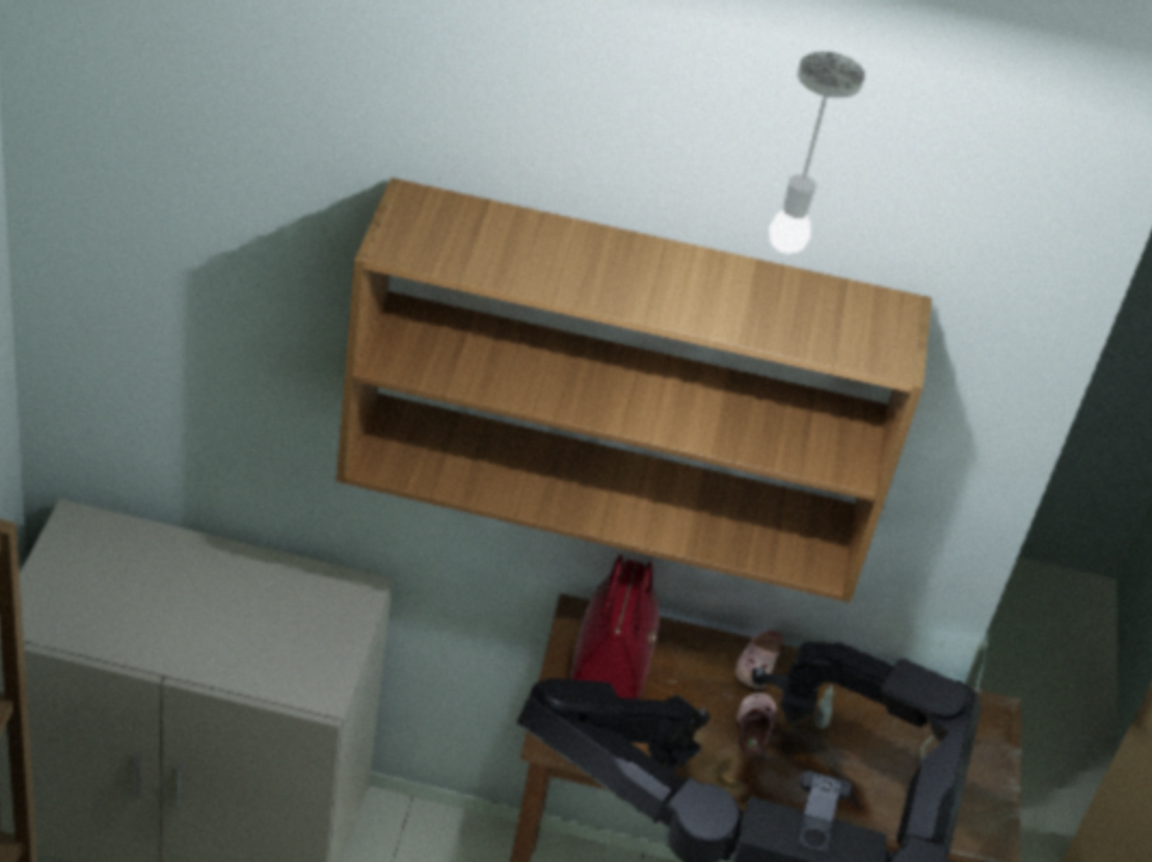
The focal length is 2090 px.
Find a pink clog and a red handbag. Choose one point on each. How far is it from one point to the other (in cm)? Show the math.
Pink clog: pixel (766, 657), depth ≈ 452.8 cm
Red handbag: pixel (630, 590), depth ≈ 435.9 cm
Difference in the image plane ≈ 34.5 cm
Depth difference = 452.8 − 435.9 = 16.9 cm
Straight-line distance = √(difference in the image plane² + depth difference²) = √(34.5² + 16.9²) = 38.4 cm
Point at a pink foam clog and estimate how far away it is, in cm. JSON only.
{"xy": [753, 720], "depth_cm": 445.1}
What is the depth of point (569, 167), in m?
3.96
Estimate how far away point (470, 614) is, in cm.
483.8
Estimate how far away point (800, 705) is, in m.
4.23
